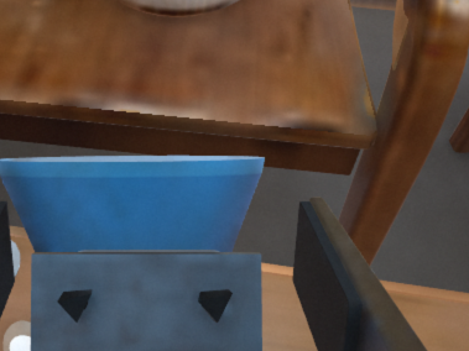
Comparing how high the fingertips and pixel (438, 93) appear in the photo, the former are lower.
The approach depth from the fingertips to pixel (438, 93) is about 0.345 metres.
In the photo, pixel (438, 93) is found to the right of the gripper.
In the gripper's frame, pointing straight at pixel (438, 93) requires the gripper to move down.
